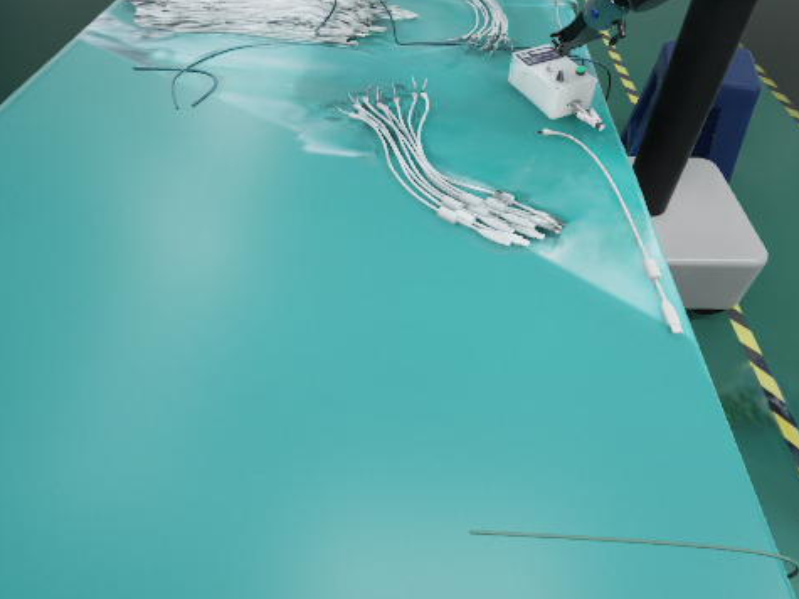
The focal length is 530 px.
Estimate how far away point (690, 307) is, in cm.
153.2
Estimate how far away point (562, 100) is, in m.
0.963
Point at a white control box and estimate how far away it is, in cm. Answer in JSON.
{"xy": [552, 95], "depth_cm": 95.7}
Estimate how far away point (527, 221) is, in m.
0.769
